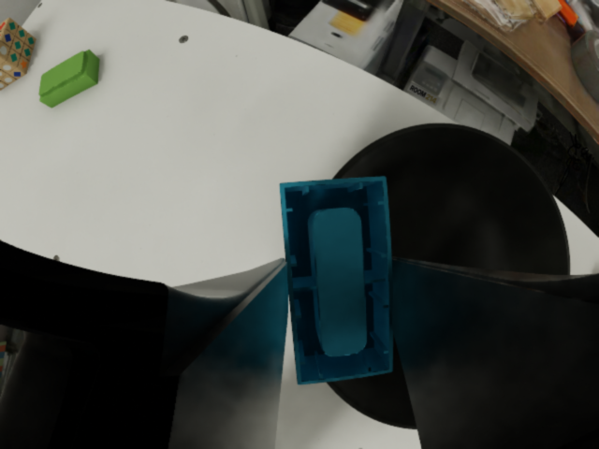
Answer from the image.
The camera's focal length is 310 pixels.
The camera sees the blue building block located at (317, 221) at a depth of 0.089 m.
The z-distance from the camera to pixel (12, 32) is 0.195 m.
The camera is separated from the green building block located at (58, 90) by 0.208 m.
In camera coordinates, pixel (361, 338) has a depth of 0.091 m.
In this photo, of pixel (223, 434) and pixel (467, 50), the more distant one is pixel (467, 50).
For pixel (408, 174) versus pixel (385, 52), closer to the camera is pixel (408, 174).
